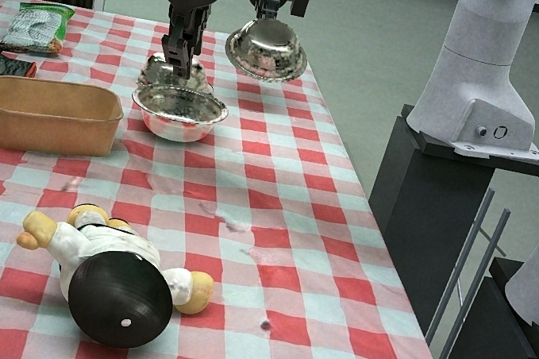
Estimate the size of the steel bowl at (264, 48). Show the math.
Physical size ≈ 10.8 cm
Edge pixels: (236, 68), (298, 37)
Size in pixels = √((298 - 236)² + (68 - 37)²) = 69 px
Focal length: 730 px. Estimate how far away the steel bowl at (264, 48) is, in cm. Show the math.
Distance from the camera = focal length × physical size / size in pixels = 730 × 10.8 / 69 = 114.3 cm
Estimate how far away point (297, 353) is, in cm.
63.8
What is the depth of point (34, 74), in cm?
107.2
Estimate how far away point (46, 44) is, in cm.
116.4
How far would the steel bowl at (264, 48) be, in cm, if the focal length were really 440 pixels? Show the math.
Distance from the camera = focal length × physical size / size in pixels = 440 × 10.8 / 69 = 68.9 cm
